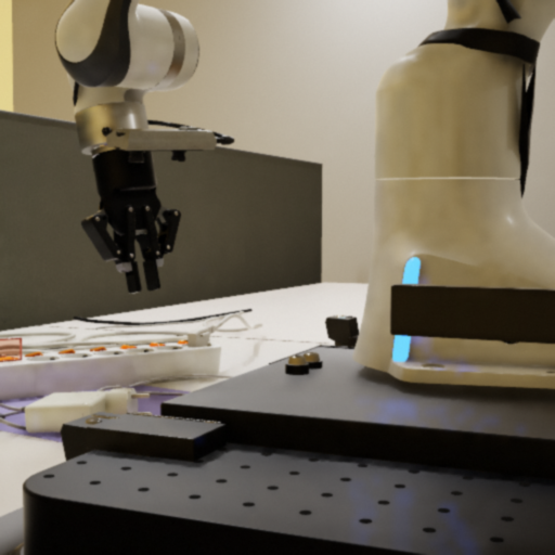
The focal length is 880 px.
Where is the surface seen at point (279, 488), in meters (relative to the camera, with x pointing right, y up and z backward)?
(0.001, -0.111, -0.463)

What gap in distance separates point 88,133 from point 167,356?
29.1 cm

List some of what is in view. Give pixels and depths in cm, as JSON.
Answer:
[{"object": "white cord", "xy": [233, 315], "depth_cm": 127.8}]

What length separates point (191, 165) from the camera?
2.24 metres

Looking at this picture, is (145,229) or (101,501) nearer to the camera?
(101,501)

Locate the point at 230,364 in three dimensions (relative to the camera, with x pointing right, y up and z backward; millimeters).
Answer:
(-68, -125, -1265)

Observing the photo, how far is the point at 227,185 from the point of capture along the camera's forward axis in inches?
95.04

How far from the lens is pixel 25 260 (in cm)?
169.7

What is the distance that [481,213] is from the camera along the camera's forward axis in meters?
0.63

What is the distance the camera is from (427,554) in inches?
14.60

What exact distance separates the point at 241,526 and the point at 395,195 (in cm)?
31.7

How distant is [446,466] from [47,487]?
220 millimetres

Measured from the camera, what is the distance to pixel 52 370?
102.6cm

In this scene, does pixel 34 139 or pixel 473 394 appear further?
pixel 34 139

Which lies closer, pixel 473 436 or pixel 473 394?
pixel 473 436

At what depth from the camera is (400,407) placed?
0.56 metres

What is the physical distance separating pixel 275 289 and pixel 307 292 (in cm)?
12.4

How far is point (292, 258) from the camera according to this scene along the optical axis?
2.82 m
